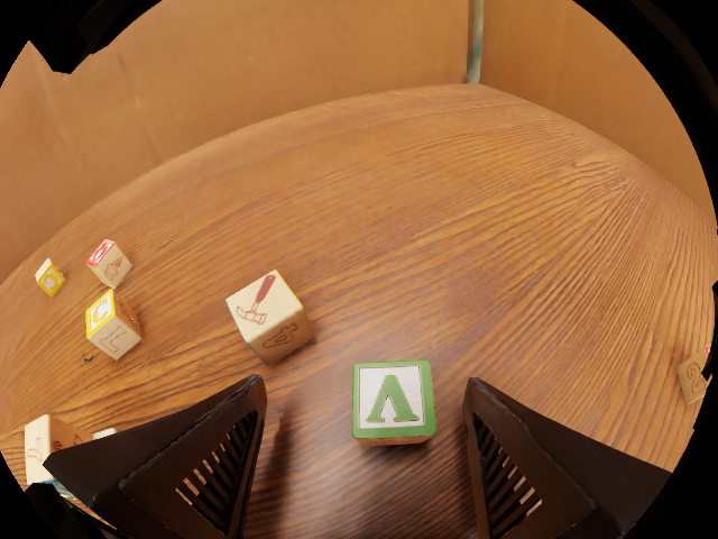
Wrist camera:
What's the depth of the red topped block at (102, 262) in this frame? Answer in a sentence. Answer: From where the picture was taken, the red topped block at (102, 262) is about 159 millimeters away.
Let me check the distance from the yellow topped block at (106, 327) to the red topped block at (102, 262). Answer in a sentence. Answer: The actual distance between the yellow topped block at (106, 327) and the red topped block at (102, 262) is close to 81 millimeters.
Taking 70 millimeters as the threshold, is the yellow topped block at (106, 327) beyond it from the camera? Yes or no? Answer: yes
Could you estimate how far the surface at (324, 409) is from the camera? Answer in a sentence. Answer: The camera's distance to the surface at (324, 409) comes out to 116 millimeters.
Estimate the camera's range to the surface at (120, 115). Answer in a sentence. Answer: Seen from the camera, the surface at (120, 115) lies at a depth of 264 millimeters.
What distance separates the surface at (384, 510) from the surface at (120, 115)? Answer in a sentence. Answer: Measured point to point, the surface at (384, 510) and the surface at (120, 115) are 533 millimeters apart.
